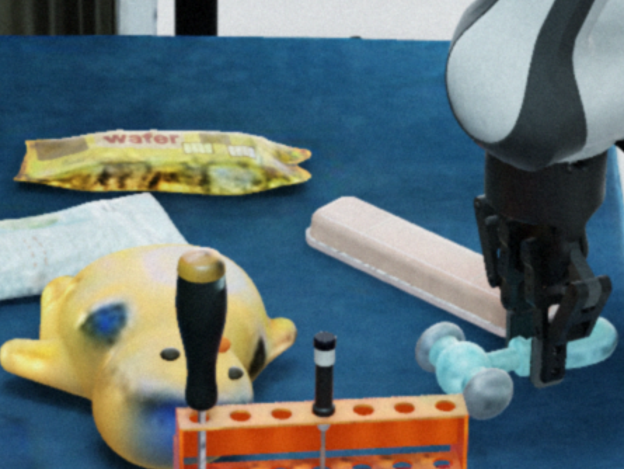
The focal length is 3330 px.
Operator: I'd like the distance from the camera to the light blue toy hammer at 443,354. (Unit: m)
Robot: About 2.10 m.
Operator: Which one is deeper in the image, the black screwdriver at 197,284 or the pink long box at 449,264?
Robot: The pink long box is further.
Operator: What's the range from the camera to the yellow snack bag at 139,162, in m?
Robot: The camera is 2.39 m from the yellow snack bag at 139,162.
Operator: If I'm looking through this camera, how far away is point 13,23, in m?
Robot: Its depth is about 2.80 m.
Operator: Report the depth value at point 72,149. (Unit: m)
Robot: About 2.42 m.
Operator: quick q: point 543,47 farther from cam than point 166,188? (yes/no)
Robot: no
